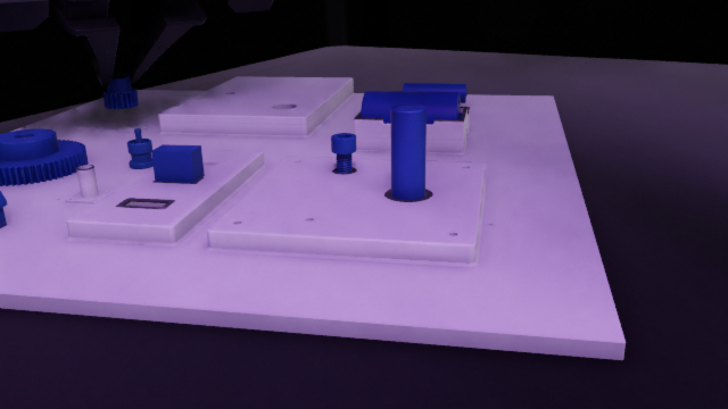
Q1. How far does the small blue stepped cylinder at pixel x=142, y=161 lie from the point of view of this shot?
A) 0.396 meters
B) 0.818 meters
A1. A

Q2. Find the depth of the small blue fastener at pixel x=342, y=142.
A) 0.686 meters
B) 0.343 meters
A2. B

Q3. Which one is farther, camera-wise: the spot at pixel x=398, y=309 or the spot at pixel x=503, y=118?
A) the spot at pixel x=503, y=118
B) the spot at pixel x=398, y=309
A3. A

